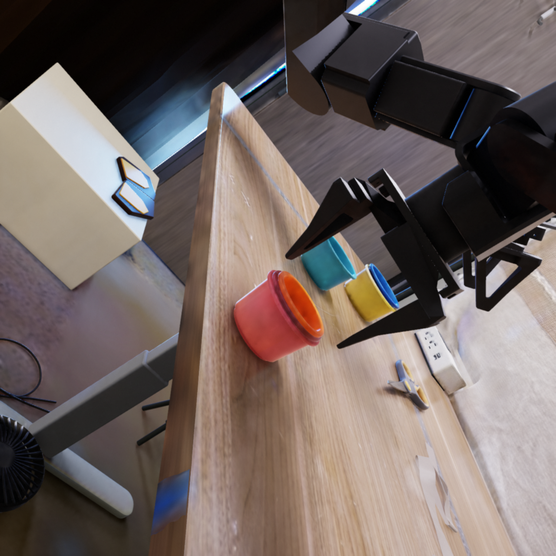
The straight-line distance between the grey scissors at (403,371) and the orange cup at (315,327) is 45 cm.
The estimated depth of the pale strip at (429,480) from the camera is 68 cm.
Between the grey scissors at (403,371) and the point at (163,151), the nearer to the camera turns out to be the grey scissors at (403,371).
